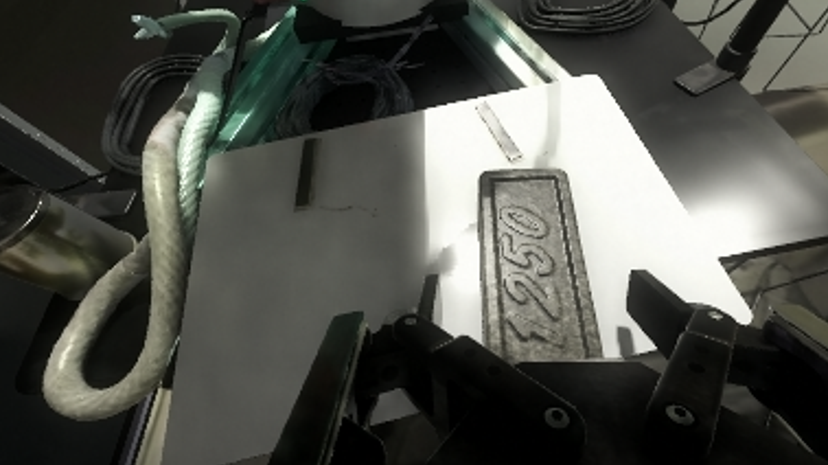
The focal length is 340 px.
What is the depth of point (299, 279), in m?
0.201
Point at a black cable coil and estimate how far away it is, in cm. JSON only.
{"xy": [601, 16], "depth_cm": 38.4}
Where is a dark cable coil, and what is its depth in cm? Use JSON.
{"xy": [393, 101], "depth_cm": 31.4}
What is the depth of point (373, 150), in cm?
24.5
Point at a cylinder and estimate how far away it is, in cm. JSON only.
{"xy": [58, 257], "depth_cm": 23.5}
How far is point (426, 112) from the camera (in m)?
0.259
